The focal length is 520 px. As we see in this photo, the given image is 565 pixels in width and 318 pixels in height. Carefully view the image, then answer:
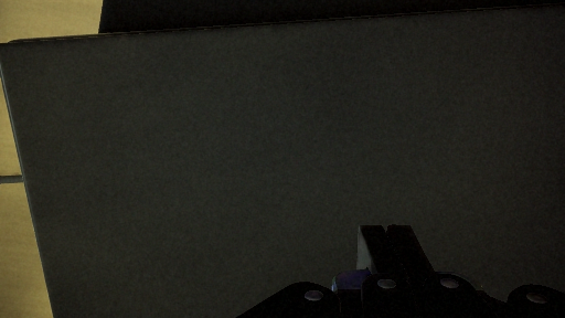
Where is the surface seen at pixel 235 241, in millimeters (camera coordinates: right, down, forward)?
(-20, 36, 225)

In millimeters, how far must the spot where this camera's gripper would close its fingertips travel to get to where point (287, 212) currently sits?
63

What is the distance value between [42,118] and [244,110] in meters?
0.078

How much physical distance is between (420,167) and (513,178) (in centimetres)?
4.5

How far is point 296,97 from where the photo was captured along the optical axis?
0.210 meters

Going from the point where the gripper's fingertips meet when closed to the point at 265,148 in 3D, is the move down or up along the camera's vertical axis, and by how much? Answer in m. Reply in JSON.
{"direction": "up", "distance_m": 0.036}

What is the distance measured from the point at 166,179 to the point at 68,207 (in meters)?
0.041

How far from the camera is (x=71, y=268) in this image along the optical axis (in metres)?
0.218

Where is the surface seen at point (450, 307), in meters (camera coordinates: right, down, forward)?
(0.037, 0.033, 0.114)

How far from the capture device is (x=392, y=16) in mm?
215

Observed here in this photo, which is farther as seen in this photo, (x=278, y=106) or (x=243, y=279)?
(x=243, y=279)

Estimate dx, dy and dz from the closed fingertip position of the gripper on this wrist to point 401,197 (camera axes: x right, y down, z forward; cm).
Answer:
(2.0, -1.4, 5.9)

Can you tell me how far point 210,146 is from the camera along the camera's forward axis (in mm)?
211

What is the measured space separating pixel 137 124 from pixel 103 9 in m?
0.052

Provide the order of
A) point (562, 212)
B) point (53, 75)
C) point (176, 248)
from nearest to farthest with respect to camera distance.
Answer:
point (53, 75), point (176, 248), point (562, 212)

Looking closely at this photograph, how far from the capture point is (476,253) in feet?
0.796

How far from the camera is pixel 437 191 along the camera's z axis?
231 mm

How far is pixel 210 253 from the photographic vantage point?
0.737ft

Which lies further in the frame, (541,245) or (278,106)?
(541,245)

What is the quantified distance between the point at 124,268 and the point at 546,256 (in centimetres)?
19.7

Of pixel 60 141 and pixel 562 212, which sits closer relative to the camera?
pixel 60 141

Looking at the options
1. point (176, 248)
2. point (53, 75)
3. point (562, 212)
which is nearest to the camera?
point (53, 75)

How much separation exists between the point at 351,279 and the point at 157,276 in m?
0.116

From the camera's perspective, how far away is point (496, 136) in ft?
0.743

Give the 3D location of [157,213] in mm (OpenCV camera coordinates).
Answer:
(-53, 23, 216)

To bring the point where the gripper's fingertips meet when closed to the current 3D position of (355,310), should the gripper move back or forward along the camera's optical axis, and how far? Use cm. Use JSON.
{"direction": "back", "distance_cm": 4.9}

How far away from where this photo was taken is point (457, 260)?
24.2 cm
